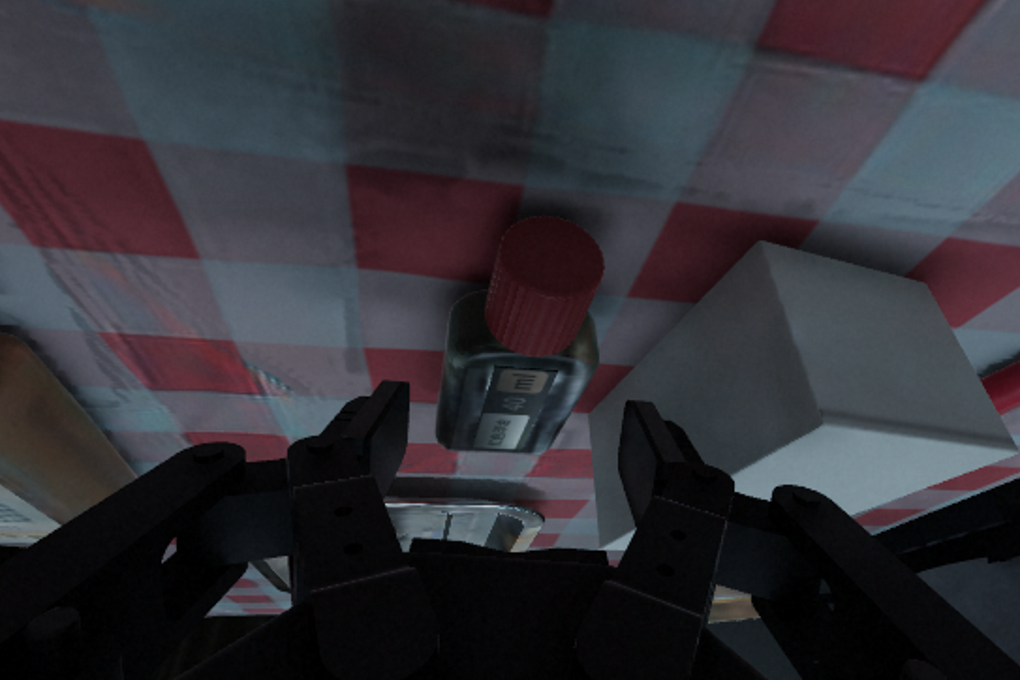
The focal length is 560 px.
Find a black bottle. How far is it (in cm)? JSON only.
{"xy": [511, 384], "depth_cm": 16.1}
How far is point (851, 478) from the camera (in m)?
0.150
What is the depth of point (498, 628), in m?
0.071
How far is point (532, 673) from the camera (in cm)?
6.5
